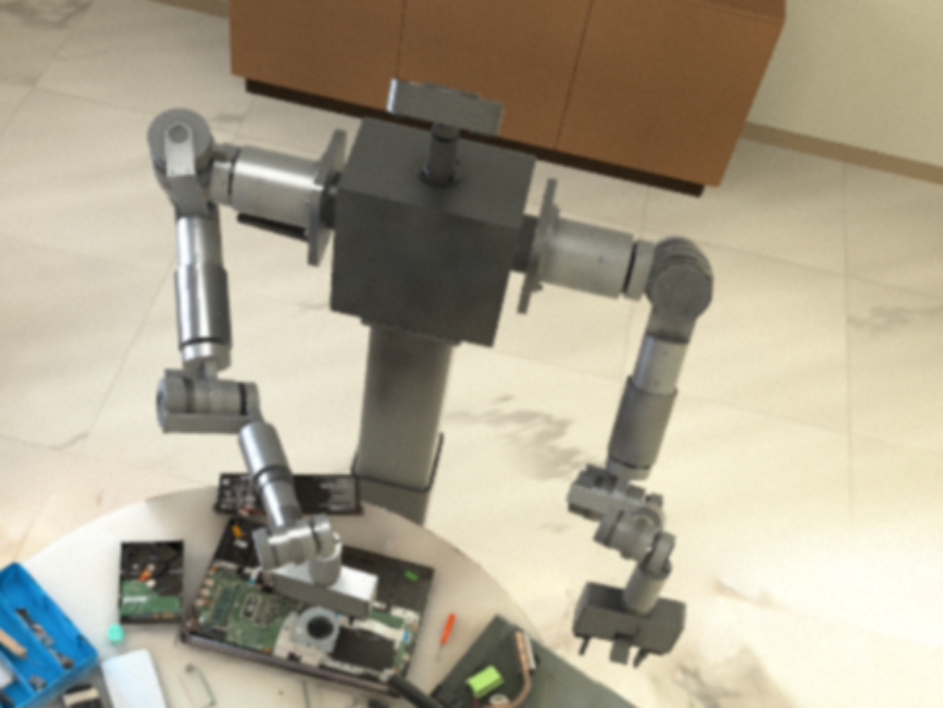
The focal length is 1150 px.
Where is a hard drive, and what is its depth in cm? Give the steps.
Location: (148, 573)
Opposite edges: (120, 582), (183, 582)
Size in the image = 183 − 120 = 63 px
True size ≈ 10.1 cm
Distance from the camera = focal length × true size / size in the image = 1150 × 10.1 / 63 = 184.4 cm
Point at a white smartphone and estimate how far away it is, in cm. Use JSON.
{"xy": [134, 669], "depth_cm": 180.0}
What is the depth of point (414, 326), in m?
1.856
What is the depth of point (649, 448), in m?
1.808
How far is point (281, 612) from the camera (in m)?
1.887
